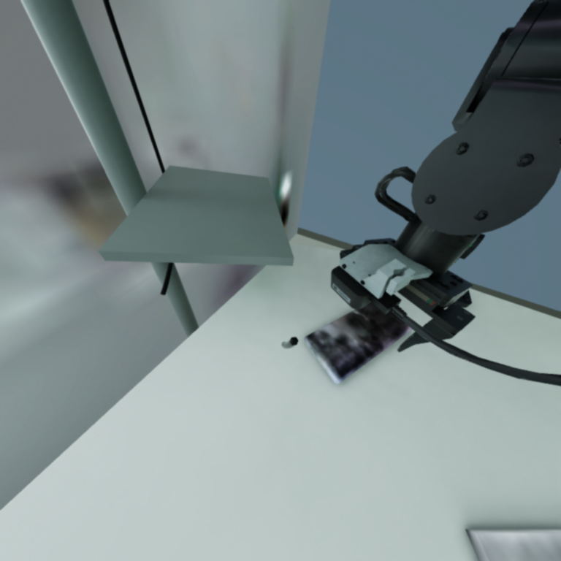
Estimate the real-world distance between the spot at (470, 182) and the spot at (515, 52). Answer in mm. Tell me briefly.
roughly 103 mm
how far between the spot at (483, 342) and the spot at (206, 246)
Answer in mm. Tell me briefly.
Estimated: 455 mm.
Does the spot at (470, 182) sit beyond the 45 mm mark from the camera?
Yes
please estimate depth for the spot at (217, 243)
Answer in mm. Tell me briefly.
Its depth is about 259 mm.
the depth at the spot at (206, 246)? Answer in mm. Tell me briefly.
Close to 251 mm.
